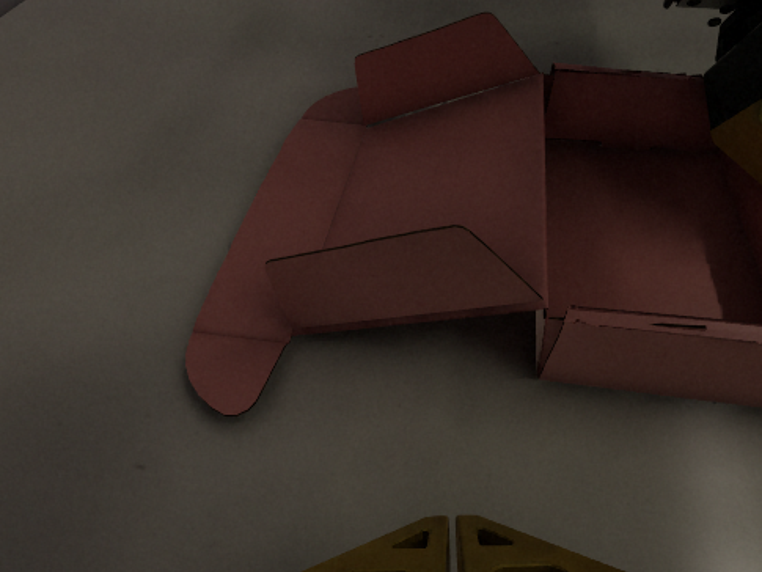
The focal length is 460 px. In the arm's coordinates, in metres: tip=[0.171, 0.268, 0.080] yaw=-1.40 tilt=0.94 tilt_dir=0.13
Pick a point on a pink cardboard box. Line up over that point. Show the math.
Pink cardboard box: at (626, 266)
Where the gripper would land: (442, 562)
Gap right in the picture: about 0.086 m
Gap up in the picture: about 0.113 m
Picture right, in the arm's axes = (cos(yaw), sin(yaw)) = (cos(-1.40), sin(-1.40)) = (0.170, -0.985)
Picture up, in the arm's axes = (-sin(yaw), cos(yaw)) = (0.985, 0.170)
Move = gap right * picture right + gap up * picture up = 0.086 * (0.170, -0.985) + 0.113 * (0.985, 0.170) = (0.126, -0.065) m
New position = tip + move = (0.171, 0.268) + (0.126, -0.065) = (0.297, 0.203) m
Distance to move = sqrt(0.126^2 + (-0.065)^2) = 0.142 m
Lined up before moving (within 0.02 m)? 0.142 >= 0.02, so no
